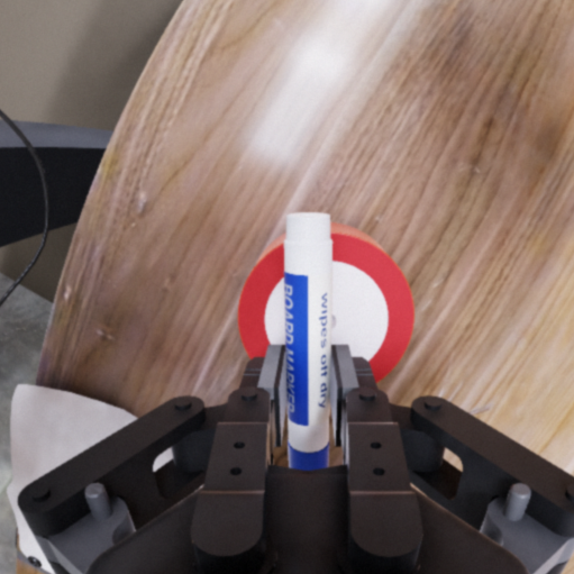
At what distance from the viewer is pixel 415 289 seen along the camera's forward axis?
235 millimetres

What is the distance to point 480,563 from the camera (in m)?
0.058

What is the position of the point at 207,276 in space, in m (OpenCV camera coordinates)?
(-0.045, -0.006, 0.240)

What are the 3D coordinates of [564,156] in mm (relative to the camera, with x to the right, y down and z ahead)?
(161, -81, 207)

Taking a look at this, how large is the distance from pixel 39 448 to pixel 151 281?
0.146 meters

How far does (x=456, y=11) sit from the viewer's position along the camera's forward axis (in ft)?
0.624

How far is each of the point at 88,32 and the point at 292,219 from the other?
122.6cm

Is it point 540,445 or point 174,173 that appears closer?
point 174,173

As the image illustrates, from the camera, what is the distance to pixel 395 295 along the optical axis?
197 millimetres

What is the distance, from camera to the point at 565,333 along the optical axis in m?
0.236

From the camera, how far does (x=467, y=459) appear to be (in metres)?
0.091

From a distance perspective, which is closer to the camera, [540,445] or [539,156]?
[539,156]

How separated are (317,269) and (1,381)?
0.970 meters

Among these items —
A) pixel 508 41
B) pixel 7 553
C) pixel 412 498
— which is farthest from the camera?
pixel 7 553

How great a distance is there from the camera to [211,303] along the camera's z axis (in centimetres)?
24.4

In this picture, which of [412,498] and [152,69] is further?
[152,69]

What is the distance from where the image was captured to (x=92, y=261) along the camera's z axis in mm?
241

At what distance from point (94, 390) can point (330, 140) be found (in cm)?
21.8

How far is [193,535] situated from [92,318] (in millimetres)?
221

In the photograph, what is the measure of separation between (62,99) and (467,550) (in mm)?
1314

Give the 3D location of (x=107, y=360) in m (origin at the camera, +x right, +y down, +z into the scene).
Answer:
(-0.117, 0.045, 0.258)

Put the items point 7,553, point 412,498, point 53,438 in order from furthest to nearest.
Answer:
point 7,553 > point 53,438 > point 412,498

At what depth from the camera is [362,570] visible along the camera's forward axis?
0.057 meters
